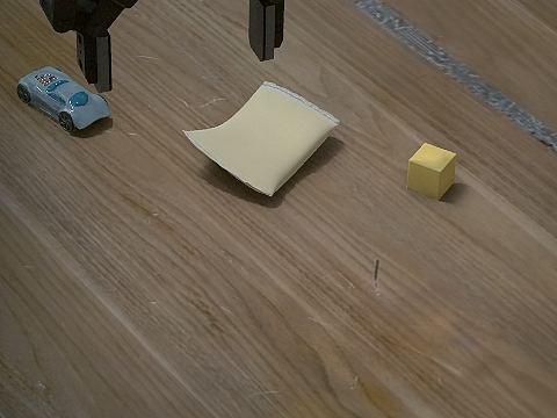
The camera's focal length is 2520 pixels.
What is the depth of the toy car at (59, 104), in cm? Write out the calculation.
True size ≈ 3.0 cm
Edges: (52, 117), (74, 81)
Size in pixels = √((74 - 52)² + (117 - 81)²) = 42 px
Depth = focal length × true size / size in pixels = 2520 × 3.0 / 42 = 180.0 cm
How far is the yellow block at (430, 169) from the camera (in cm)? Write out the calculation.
True size ≈ 3.5 cm
Edges: (422, 195), (439, 147)
Size in pixels = √((439 - 422)² + (195 - 147)²) = 51 px
Depth = focal length × true size / size in pixels = 2520 × 3.5 / 51 = 172.9 cm
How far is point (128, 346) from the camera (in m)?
1.586
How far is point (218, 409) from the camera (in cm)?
154.5
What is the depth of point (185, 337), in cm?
159.7
